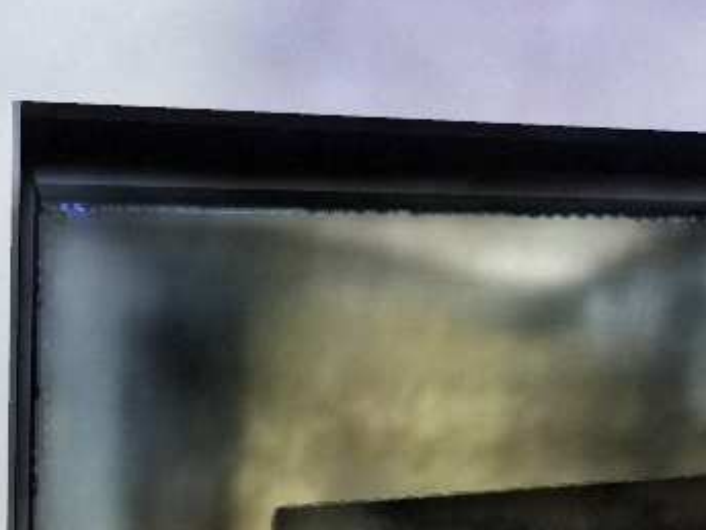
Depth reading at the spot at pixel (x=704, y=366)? 269 mm
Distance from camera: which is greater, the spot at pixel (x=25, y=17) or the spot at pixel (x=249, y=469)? the spot at pixel (x=249, y=469)
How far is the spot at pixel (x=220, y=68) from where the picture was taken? 217 mm
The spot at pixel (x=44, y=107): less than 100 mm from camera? nope
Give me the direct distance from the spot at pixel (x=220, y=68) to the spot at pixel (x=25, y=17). 33 mm
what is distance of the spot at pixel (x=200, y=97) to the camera 217 mm
